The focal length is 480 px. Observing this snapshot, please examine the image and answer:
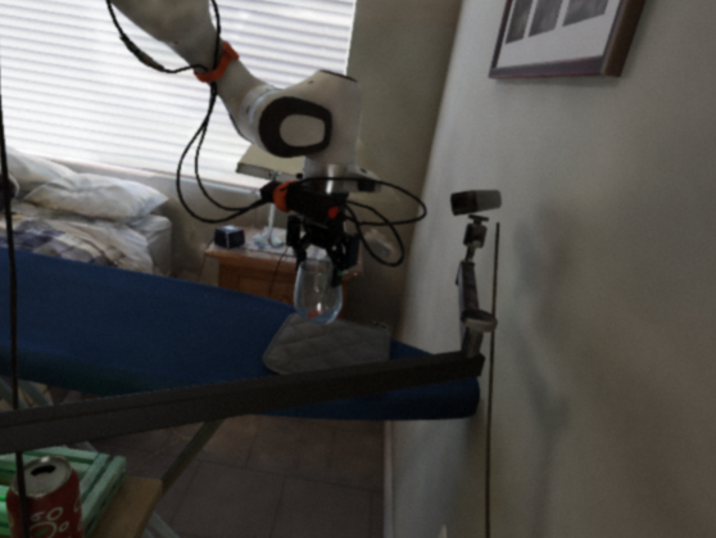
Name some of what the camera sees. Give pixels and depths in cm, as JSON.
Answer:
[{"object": "glass cup", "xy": [308, 290], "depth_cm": 83.5}, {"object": "black alarm clock", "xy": [238, 235], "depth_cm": 196.3}, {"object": "white pillow", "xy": [94, 189], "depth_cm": 185.1}]

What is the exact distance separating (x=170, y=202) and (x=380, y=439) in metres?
1.508

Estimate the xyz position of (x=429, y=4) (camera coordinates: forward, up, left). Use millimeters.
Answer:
(1976, 1107, -297)

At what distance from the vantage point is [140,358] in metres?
0.790

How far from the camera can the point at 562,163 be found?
2.136 ft

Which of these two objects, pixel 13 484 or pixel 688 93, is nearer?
pixel 688 93

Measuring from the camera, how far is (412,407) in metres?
0.811

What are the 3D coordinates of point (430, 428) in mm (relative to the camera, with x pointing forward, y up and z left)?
(1214, -400, -182)

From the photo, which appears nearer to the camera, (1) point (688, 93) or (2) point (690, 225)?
(2) point (690, 225)

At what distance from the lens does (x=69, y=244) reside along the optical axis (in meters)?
1.612

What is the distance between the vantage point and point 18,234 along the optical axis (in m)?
1.589

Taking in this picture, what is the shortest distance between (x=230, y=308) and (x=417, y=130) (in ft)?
4.865

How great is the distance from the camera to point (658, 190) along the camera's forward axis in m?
0.429

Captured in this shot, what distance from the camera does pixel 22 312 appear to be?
858 millimetres

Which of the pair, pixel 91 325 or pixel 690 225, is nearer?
pixel 690 225

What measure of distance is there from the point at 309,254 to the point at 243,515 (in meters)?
0.990

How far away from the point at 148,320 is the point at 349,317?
1676 mm

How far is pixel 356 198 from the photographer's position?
2291mm
